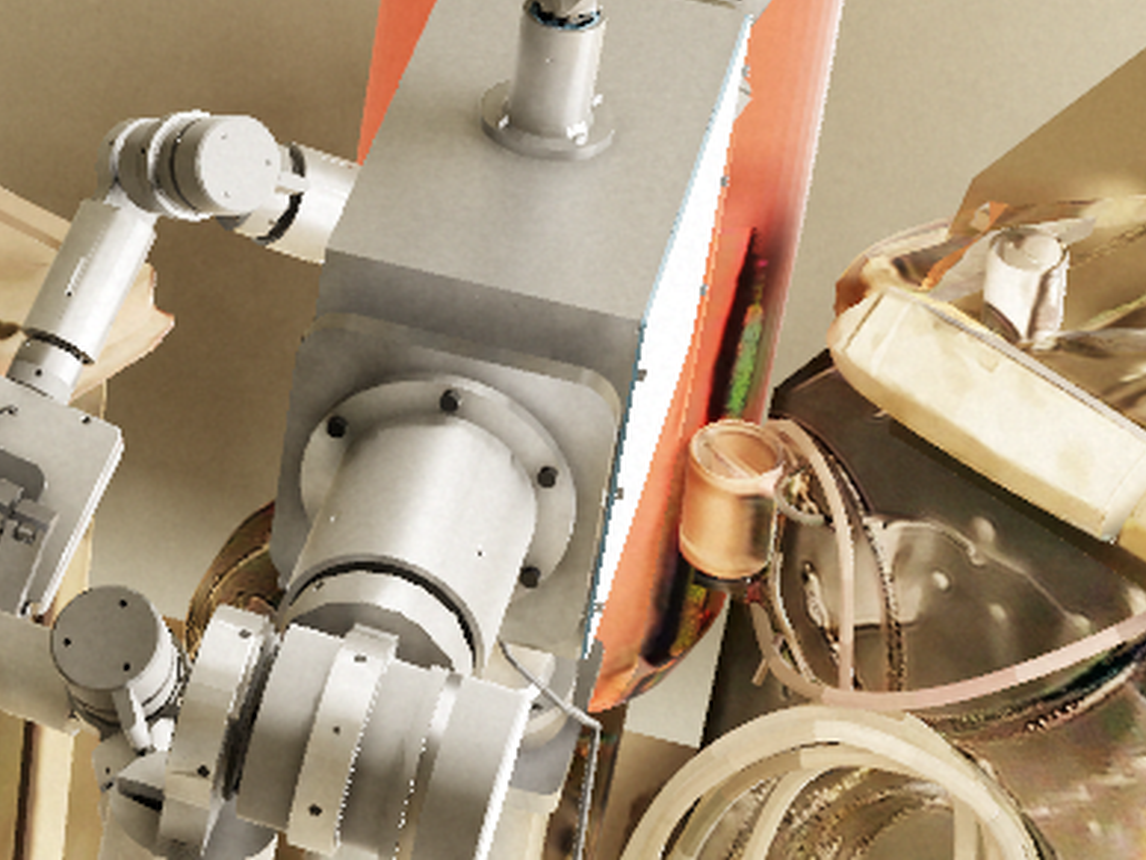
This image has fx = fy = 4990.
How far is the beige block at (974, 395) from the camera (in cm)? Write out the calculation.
Physical size ≈ 27.3 cm
Endpoints: (845, 312), (1136, 499)
Size in the image = √((1136 − 845)² + (499 − 312)²) = 346 px
Depth = focal length × physical size / size in the image = 4990 × 27.3 / 346 = 393.7 cm
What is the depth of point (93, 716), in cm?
259.5
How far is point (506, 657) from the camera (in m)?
2.740
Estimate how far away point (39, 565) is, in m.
2.999
